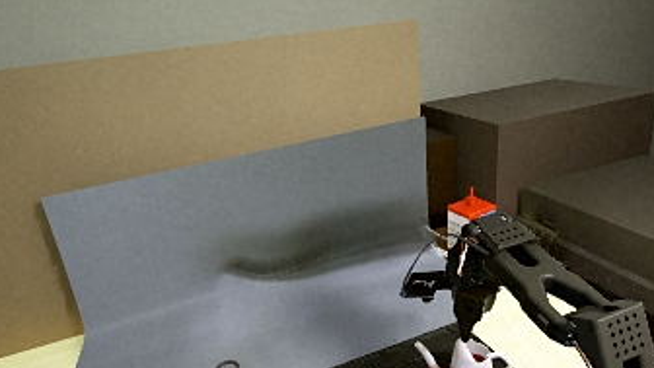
<question>In this image, is the spot at pixel 131,41 over 80 inches away from the camera? Write 1 for yes and 0 for no.</question>
<answer>0</answer>
<question>Tell me the distance from the camera to the spot at pixel 617,236. Answer in inches.</question>
<answer>30.6</answer>
<question>Find the distance between the spot at pixel 645,18 and the camera. Answer in inches.</question>
<answer>61.3</answer>
<question>Now find how far the spot at pixel 547,189 is from the spot at pixel 232,306. Answer in inches.</question>
<answer>25.3</answer>
